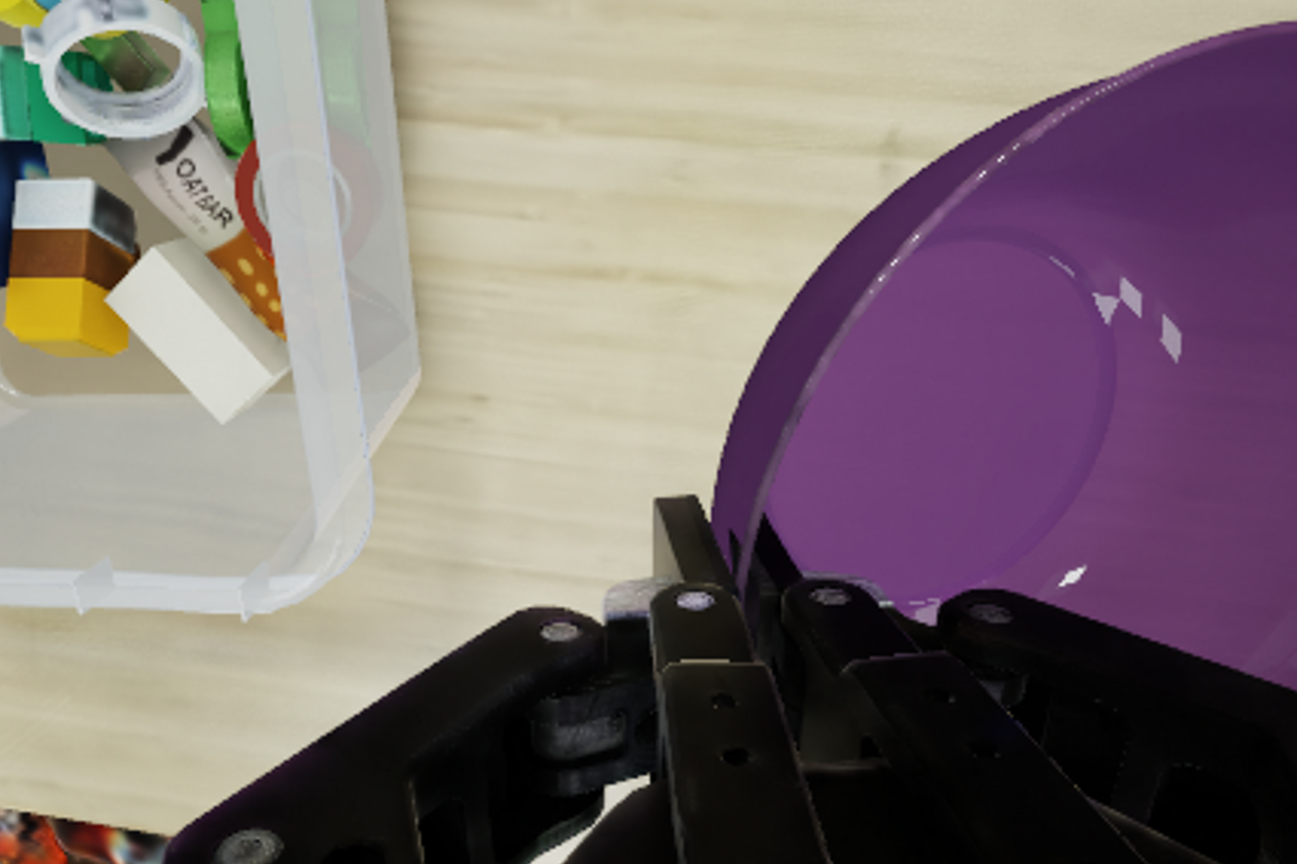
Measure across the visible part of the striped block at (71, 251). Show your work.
Actual size ≈ 6.7 cm
Edge pixels: (65, 357), (76, 180)
Size in pixels = √((76 - 65)² + (357 - 180)²) = 177 px
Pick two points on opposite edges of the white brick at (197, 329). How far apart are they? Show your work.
Actual size ≈ 4.1 cm
Edge pixels: (163, 362), (236, 293)
Size in pixels = √((236 - 163)² + (362 - 293)²) = 100 px
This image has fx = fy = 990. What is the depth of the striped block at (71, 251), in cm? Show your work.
Depth = focal length × actual size / size in pixels = 990 × 6.7 / 177 = 37.5 cm
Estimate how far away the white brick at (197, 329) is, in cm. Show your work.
Depth = focal length × actual size / size in pixels = 990 × 4.1 / 100 = 40.6 cm
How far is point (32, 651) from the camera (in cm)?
51.6
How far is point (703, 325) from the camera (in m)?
0.392
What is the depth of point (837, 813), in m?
0.093
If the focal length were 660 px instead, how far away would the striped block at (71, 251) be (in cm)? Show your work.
Depth = focal length × actual size / size in pixels = 660 × 6.7 / 177 = 25.0 cm
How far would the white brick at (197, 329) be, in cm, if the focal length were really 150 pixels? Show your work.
Depth = focal length × actual size / size in pixels = 150 × 4.1 / 100 = 6.2 cm
